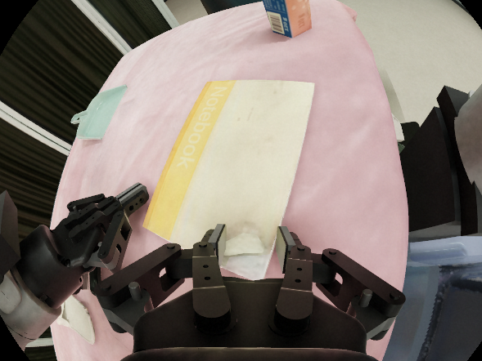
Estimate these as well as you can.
the thin booklet at (237, 145) offset from fingertips along pointing direction ... 5.7 cm.
the spot at pixel (272, 239)/the blue box at (285, 18) closer to jaws ... The spot at pixel (272, 239).
claw tip to the spot at pixel (109, 110) distance ... 44.0 cm.
fingertips to the spot at pixel (307, 15) ... 32.8 cm.
gripper line-up move for the thin booklet at (237, 145) ... Left: 1.4 cm; up: 7.4 cm.
